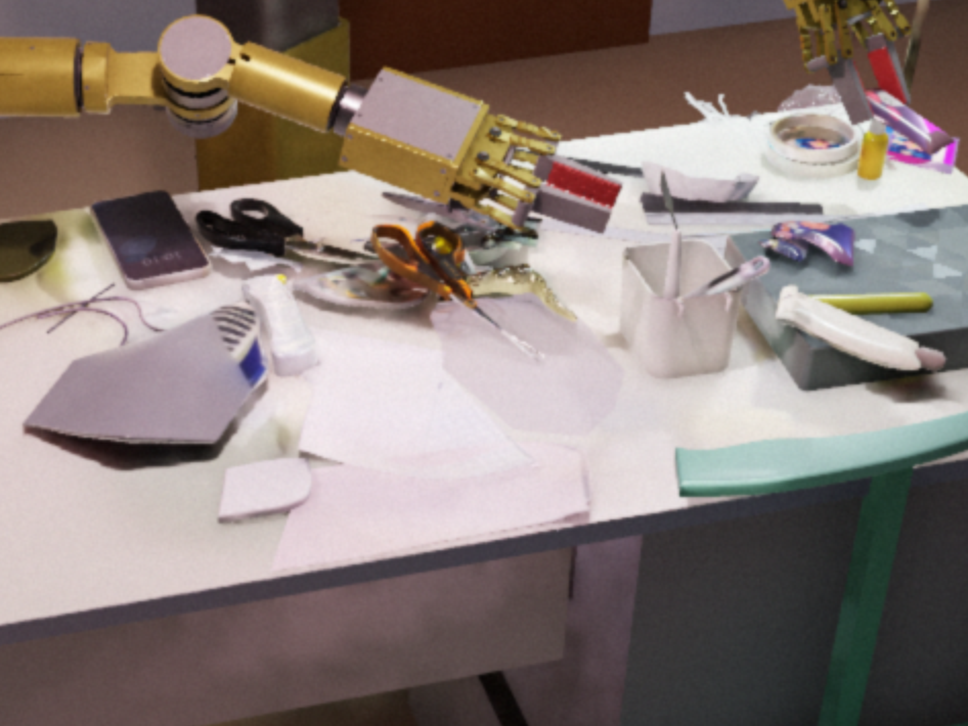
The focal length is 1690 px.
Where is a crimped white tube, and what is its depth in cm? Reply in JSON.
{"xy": [846, 336], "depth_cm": 134.7}
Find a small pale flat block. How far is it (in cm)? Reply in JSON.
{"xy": [256, 481], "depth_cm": 129.5}
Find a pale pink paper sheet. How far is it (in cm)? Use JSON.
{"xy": [393, 512], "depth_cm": 127.0}
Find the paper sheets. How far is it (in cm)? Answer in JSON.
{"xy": [383, 418], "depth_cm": 137.2}
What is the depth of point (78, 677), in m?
1.34
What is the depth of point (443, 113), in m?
1.36
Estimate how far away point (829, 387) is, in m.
1.38
